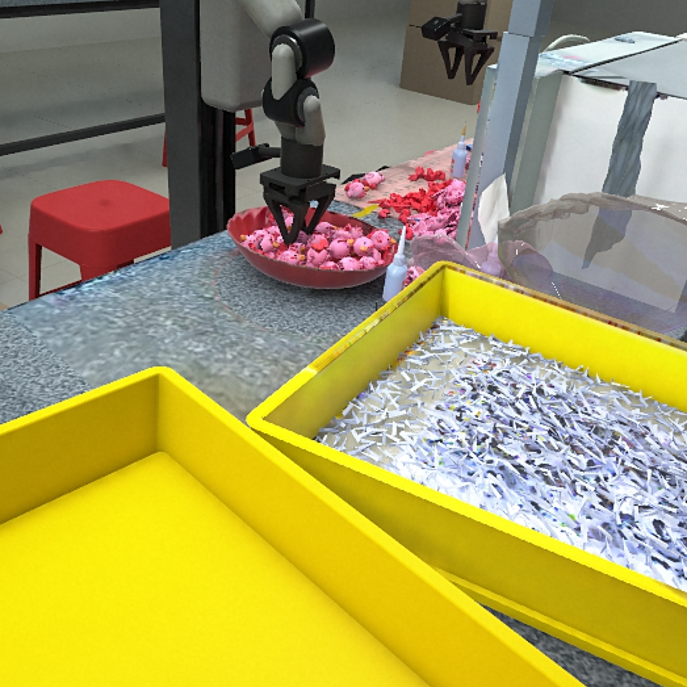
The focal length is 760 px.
1. The surface at (210, 126) vs the yellow crate at (590, 585), which is nearer the lens?
yellow crate at (590, 585)
2. Out of the surface at (180, 210) and the surface at (452, 573), which one is the farther away?
surface at (180, 210)
3. Can you tell if the surface at (196, 523) is more than 0.29 meters away from the camera? Reply YES or NO.
YES
4. Please report the distance between the lens and the surface at (78, 654). In m, please. Leave out the unit.
0.526
5. Next, the distance between the surface at (180, 210) and the yellow crate at (590, 585). In m, please. Leave out the unit.
1.305
6. What's the range from the camera to the surface at (164, 554) in m? Leave out the unit.
0.612
7. From the camera, how far is the surface at (99, 502) in m? Leave out the unit.
0.657
8. How much distance lies between the surface at (78, 654) and the surface at (164, 554), point to point in m? Leave out the unit.
0.106
